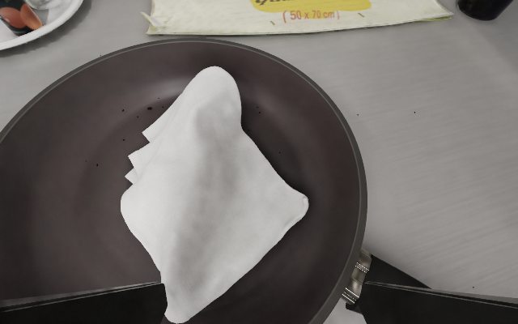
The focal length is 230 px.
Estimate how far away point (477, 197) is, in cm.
25.7
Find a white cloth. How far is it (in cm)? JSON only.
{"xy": [188, 177], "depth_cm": 18.1}
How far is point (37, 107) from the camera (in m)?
0.214
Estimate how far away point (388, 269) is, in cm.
16.4
